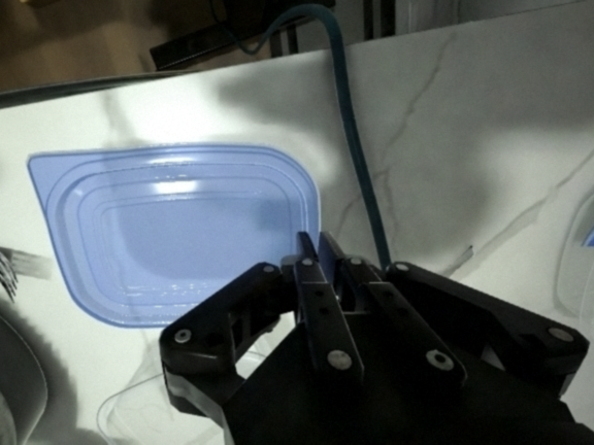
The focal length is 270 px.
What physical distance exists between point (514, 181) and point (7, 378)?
46.9cm

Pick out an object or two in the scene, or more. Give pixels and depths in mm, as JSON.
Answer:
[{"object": "dark blue power cable", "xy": [371, 214], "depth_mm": 203}]

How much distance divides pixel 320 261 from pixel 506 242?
215mm

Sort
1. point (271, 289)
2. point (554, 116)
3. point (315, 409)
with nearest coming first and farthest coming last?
point (315, 409)
point (271, 289)
point (554, 116)

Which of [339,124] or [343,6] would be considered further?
[343,6]

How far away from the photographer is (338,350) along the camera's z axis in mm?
72

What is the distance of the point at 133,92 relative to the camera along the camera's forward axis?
0.174 metres

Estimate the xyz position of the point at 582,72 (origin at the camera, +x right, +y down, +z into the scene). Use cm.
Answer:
(21.1, -11.4, 24.0)

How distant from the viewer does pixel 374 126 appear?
220mm

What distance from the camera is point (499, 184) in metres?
0.262

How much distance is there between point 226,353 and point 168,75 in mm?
276

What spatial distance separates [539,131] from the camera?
251 millimetres

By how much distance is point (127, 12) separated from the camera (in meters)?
0.833

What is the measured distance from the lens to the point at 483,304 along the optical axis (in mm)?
105

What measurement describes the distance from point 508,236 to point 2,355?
46.7 cm

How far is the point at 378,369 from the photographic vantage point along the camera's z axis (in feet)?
0.251

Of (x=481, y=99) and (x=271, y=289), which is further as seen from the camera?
(x=481, y=99)

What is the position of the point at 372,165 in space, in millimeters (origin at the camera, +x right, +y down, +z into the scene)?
(58, -47, 231)
